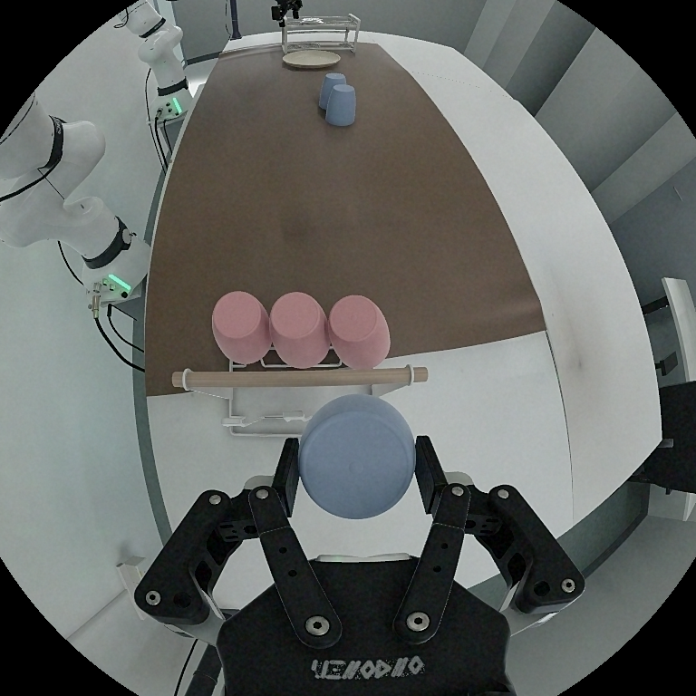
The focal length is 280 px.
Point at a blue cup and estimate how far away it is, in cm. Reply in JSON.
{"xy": [344, 464], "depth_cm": 11.9}
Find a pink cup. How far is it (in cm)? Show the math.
Position in the image: (370, 331)
Opposite edges: (330, 341), (386, 323)
Size in the image = √((386 − 330)² + (341 − 323)²) = 59 px
Real size ≈ 6.6 cm
Depth = focal length × real size / size in the image = 280 × 6.6 / 59 = 31.3 cm
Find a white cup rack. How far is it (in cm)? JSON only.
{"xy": [206, 383], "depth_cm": 23.5}
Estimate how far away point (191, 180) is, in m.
0.490
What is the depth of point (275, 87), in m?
0.612
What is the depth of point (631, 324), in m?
0.567
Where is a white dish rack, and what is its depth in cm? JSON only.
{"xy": [303, 46], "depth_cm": 69.0}
